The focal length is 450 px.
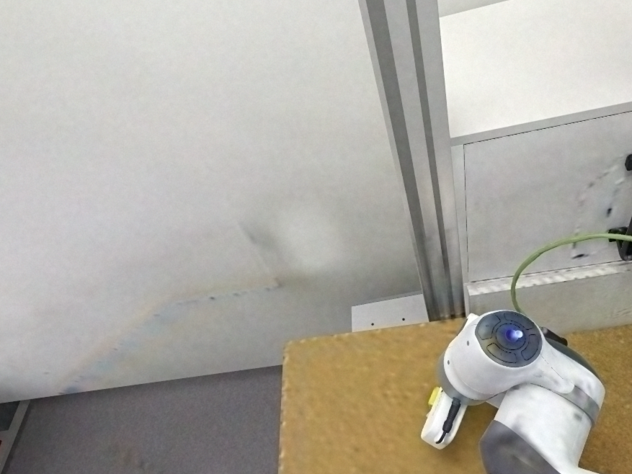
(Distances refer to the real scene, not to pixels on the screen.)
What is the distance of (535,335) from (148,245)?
3.906ft

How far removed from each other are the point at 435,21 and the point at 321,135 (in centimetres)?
63.0

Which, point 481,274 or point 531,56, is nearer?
point 531,56

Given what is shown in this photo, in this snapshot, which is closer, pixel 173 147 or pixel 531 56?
pixel 531 56

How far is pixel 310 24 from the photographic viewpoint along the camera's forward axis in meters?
0.887

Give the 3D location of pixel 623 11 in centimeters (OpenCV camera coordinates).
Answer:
(48.9, -35.9, 70.9)

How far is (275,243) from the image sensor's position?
140.7cm

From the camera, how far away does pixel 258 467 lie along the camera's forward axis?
6.759 feet

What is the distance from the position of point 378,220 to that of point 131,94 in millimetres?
720

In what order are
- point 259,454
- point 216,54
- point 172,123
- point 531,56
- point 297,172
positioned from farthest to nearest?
1. point 259,454
2. point 297,172
3. point 172,123
4. point 216,54
5. point 531,56

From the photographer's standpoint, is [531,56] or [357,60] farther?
[357,60]

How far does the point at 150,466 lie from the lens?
221.6 centimetres

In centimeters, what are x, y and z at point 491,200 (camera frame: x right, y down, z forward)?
(28.8, -6.0, 73.4)

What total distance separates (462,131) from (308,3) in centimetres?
42.5

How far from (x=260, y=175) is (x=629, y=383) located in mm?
967

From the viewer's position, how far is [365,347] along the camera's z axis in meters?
0.936

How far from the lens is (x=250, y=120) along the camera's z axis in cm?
106.0

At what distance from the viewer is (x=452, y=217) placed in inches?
27.69

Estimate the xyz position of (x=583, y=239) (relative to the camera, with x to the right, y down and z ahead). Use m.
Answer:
(0.316, 0.003, 0.528)

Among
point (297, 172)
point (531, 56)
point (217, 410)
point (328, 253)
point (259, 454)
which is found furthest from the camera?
point (217, 410)

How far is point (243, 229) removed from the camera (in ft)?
4.452

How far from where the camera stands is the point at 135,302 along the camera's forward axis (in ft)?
5.473

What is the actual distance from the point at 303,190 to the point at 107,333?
1139mm
